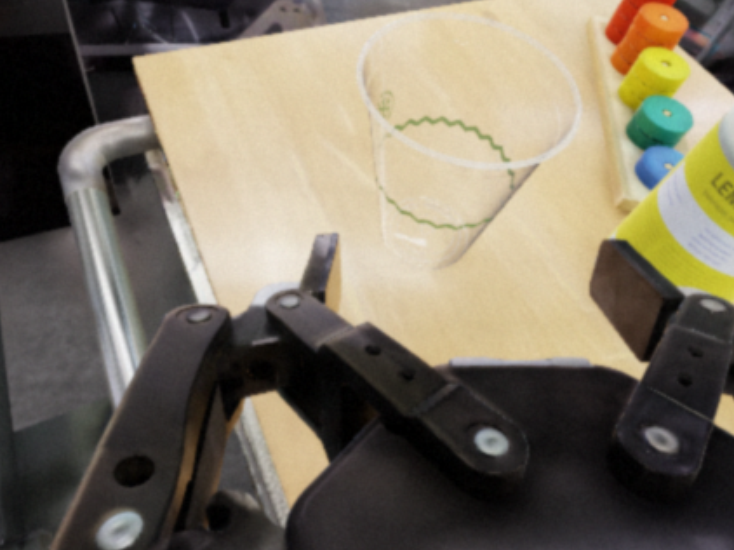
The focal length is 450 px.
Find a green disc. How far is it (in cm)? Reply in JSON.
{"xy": [663, 127], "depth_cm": 31.0}
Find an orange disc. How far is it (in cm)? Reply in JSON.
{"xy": [661, 30], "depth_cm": 33.3}
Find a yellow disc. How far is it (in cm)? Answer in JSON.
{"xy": [653, 61], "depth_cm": 32.9}
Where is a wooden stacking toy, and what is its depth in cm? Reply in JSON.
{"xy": [625, 152], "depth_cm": 32.4}
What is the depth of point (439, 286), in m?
0.263
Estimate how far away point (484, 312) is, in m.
0.258
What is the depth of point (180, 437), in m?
0.070
